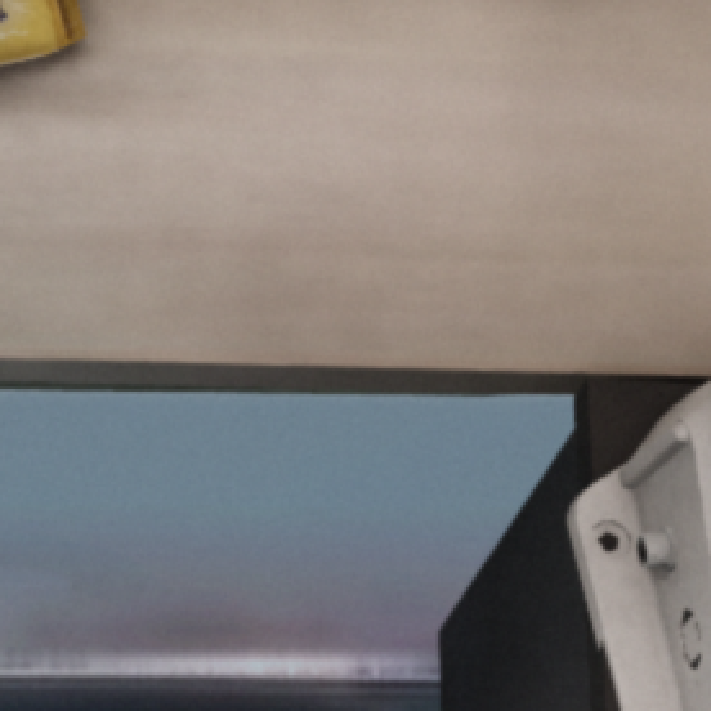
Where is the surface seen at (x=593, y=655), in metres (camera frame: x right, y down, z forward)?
(0.094, 0.119, 1.271)

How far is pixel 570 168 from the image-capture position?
1.36 meters

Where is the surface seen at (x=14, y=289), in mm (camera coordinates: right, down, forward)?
(-139, -27, 1293)

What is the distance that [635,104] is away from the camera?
4.542 ft

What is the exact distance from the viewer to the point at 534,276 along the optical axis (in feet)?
4.40

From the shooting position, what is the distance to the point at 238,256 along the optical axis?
1.32 m

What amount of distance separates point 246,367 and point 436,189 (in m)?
0.12

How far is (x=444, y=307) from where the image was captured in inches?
52.26

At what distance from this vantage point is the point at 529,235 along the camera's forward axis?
134.9cm

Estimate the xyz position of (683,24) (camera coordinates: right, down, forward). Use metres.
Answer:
(0.145, -0.146, 1.405)

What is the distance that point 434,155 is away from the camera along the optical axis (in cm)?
135.5

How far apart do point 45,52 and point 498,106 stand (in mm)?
197

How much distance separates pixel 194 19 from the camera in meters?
1.36

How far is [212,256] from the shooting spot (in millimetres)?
1316
